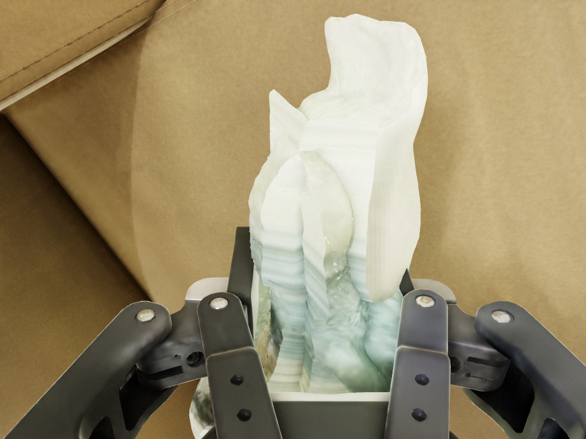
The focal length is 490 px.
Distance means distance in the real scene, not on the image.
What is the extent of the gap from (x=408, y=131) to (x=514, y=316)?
5.7cm

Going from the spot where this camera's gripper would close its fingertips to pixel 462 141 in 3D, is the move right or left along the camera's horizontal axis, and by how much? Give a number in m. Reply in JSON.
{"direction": "right", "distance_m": 0.063}

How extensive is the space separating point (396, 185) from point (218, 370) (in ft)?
0.194

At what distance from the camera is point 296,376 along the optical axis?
0.508ft

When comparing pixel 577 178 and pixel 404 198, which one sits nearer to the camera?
pixel 404 198

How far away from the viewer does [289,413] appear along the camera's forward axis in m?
0.103

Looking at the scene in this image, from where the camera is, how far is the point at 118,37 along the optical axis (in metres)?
0.236

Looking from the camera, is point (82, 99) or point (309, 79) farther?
point (82, 99)

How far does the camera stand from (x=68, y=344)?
0.463 metres

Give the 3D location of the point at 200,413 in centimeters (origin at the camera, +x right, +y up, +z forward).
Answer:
(-3.3, -6.8, 17.2)

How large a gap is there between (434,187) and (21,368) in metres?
0.402

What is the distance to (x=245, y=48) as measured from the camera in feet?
0.740

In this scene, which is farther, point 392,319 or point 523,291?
point 523,291

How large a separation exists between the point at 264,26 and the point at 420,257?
0.136 m

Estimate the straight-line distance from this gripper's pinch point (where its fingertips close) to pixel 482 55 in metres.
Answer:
0.096

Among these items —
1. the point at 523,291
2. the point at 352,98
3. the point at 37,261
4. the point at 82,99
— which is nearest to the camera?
the point at 352,98

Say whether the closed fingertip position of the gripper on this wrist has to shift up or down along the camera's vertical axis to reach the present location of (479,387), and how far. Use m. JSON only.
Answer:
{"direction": "down", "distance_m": 0.035}

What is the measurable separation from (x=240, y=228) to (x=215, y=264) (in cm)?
16.4

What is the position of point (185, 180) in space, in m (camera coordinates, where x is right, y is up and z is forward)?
(-0.064, 0.023, 0.289)

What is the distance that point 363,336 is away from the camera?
0.455ft

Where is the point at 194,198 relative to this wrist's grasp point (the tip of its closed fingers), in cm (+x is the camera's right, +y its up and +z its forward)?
(-6.7, 2.2, 11.7)

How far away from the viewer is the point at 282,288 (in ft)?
0.464

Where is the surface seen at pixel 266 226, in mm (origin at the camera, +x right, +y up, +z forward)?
(-7, -2, 135)

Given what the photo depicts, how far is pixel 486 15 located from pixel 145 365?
163 millimetres

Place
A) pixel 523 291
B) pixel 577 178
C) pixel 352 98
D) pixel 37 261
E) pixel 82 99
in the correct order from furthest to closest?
pixel 37 261 > pixel 82 99 > pixel 523 291 > pixel 577 178 > pixel 352 98

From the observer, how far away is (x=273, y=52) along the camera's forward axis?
220 millimetres

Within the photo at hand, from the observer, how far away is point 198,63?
0.240 meters
